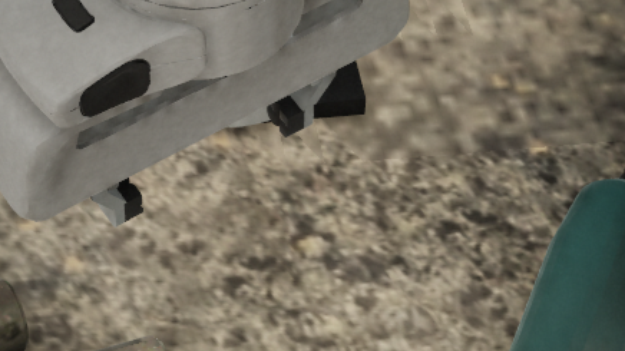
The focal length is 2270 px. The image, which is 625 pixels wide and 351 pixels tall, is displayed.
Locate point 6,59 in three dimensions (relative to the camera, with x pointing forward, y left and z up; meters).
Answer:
(0.907, 0.122, 0.046)

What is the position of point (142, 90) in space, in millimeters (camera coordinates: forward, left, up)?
(908, 68, 34)

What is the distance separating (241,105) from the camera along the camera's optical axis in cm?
99.0

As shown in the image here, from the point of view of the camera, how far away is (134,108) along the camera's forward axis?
950 mm

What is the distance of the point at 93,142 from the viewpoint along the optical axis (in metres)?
0.95

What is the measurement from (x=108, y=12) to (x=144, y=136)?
3.24 inches

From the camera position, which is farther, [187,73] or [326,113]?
[326,113]

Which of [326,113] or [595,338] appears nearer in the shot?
[595,338]

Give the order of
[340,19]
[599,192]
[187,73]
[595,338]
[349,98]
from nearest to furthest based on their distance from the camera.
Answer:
1. [187,73]
2. [340,19]
3. [595,338]
4. [599,192]
5. [349,98]

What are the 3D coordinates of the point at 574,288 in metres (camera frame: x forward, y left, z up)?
(1.271, -0.147, -0.064)

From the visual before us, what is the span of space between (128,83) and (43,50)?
3.6 centimetres

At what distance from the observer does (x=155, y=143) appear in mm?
973

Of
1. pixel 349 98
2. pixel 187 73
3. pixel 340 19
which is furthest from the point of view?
pixel 349 98

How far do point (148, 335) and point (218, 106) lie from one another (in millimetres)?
309

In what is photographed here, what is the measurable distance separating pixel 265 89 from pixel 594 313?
34.1 centimetres

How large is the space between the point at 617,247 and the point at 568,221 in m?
0.04

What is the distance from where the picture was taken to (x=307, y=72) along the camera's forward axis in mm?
1002

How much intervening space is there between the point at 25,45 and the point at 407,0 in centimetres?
19.2

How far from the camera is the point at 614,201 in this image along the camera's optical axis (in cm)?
132.8

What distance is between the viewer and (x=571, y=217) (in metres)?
1.33

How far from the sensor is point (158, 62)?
90.0cm

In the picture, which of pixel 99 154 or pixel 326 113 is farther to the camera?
pixel 326 113

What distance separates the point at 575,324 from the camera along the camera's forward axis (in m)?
1.25
